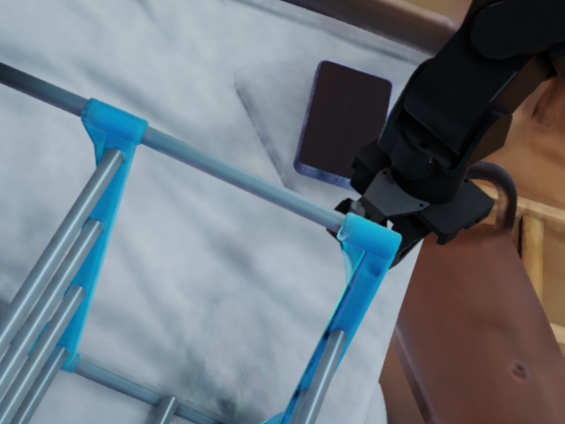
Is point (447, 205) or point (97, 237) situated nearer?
point (97, 237)

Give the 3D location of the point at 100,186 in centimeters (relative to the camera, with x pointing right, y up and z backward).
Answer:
(-11.7, 1.6, -99.3)

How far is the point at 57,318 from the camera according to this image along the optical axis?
1.08 metres

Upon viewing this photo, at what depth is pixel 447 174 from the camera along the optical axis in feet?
3.85

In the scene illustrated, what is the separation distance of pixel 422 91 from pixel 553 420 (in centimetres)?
41.2

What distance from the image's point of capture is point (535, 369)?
1.45m

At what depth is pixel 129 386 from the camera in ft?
3.85

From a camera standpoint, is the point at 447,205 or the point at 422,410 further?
the point at 422,410

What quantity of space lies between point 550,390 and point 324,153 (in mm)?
305

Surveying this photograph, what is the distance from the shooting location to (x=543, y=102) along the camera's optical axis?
2229mm

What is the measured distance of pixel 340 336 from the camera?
105.5 centimetres

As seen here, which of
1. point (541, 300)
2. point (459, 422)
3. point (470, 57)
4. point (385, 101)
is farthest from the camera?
point (541, 300)

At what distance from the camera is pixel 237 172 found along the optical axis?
1007 millimetres

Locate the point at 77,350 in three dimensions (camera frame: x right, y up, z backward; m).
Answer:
(-0.155, -0.105, -1.172)

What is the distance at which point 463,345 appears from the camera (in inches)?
56.77

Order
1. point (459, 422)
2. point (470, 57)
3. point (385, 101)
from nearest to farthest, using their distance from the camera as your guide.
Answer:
point (470, 57), point (459, 422), point (385, 101)

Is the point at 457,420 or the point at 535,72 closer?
the point at 535,72

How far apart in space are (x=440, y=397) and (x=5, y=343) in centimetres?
59.2

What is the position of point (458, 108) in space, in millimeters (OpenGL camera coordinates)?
(129, 76, -1128)

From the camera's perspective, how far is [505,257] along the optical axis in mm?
1542

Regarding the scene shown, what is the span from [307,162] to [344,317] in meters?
0.35

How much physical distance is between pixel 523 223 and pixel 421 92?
0.97 m

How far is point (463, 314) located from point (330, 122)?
0.739ft
